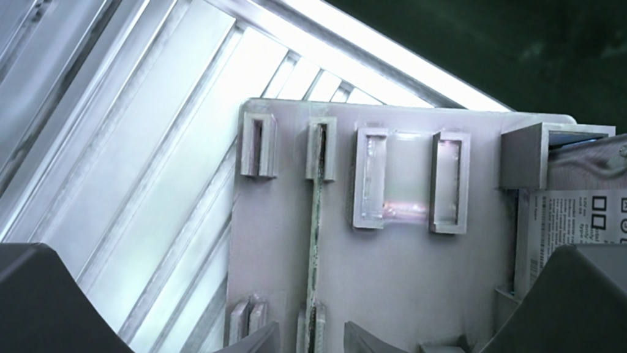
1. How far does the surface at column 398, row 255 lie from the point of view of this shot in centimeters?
21.5
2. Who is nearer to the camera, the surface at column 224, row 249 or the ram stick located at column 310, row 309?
ram stick located at column 310, row 309
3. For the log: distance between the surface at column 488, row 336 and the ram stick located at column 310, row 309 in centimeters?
11.3
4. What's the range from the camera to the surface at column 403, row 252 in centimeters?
21.5
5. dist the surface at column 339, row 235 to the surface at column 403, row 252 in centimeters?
4.1
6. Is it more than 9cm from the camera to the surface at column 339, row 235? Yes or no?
yes
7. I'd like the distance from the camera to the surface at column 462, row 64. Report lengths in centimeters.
106.2
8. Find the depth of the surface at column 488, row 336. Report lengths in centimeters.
21.2
